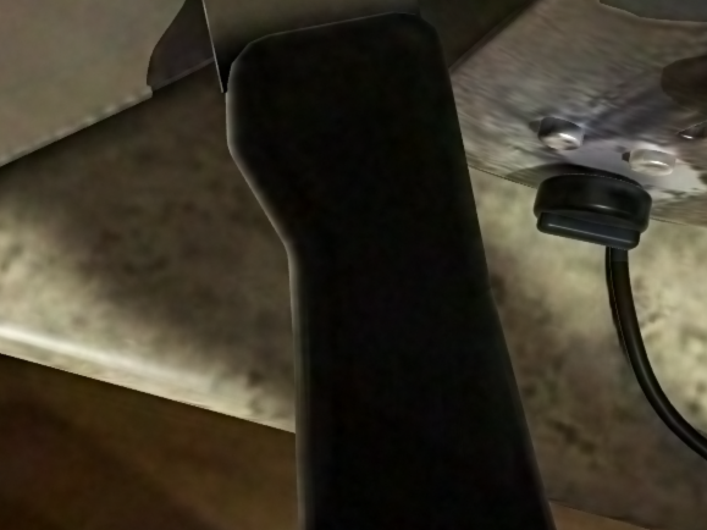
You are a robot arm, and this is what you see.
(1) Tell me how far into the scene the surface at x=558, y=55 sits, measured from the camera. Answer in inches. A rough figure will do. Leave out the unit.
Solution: 9
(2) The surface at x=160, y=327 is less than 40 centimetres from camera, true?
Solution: yes
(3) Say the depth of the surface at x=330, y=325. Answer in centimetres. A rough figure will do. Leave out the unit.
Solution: 12
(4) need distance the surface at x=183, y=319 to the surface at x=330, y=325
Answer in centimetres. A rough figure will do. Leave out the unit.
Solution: 20
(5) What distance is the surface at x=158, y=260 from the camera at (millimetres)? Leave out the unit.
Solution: 314
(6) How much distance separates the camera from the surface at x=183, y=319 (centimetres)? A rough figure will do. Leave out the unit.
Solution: 31
